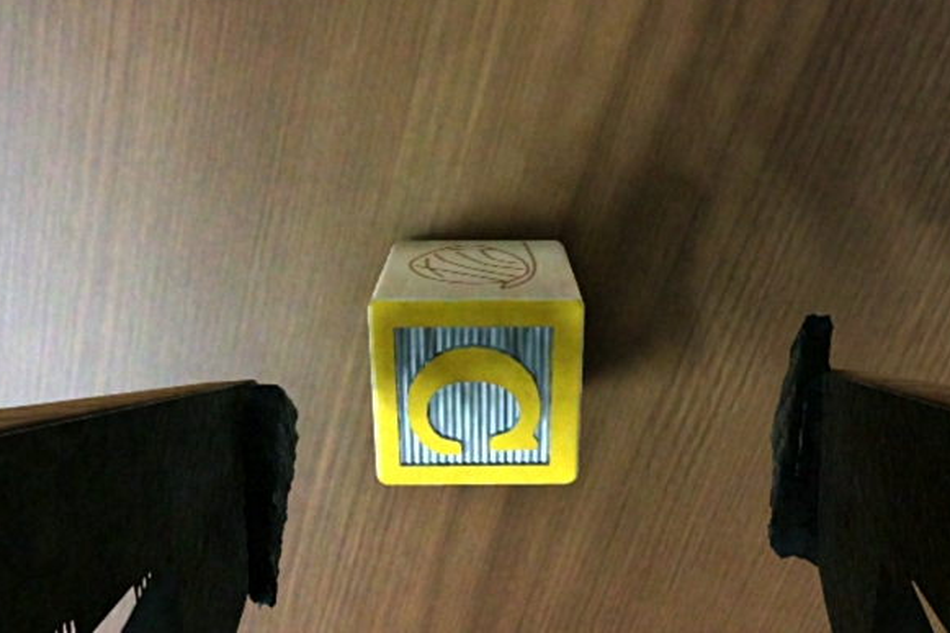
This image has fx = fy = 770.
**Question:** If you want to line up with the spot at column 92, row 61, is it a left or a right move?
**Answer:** The answer is left.

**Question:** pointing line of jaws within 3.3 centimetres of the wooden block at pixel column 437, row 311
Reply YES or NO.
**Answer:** YES

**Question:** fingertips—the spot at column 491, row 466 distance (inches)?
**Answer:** approx 0.8 inches

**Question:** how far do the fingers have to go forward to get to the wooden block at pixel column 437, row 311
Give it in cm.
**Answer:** Roughly 1.5 centimetres ahead of the tips.

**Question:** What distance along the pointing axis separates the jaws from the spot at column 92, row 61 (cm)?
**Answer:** Estimated 4.4 centimetres.

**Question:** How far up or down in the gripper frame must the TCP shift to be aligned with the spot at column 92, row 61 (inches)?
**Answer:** Move 1.7 inches up.

